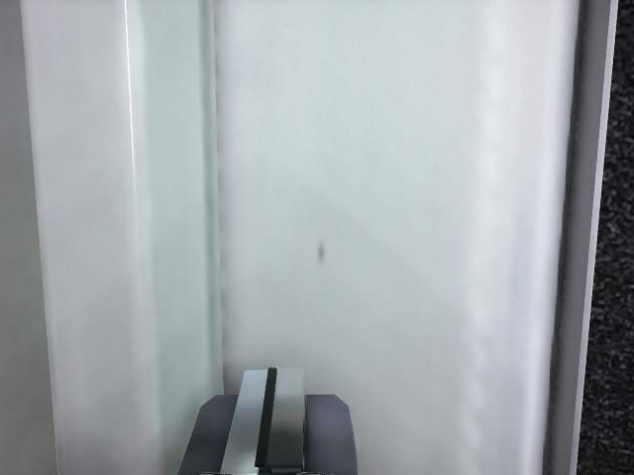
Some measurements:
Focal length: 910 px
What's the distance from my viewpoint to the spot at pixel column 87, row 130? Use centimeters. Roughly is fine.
16

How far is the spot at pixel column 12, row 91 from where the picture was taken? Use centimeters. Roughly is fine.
57

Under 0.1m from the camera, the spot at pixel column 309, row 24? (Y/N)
N

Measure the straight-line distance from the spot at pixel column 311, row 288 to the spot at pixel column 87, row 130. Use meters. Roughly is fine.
0.05

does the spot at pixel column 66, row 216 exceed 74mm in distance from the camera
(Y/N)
Y

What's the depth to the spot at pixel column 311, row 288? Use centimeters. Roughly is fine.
18

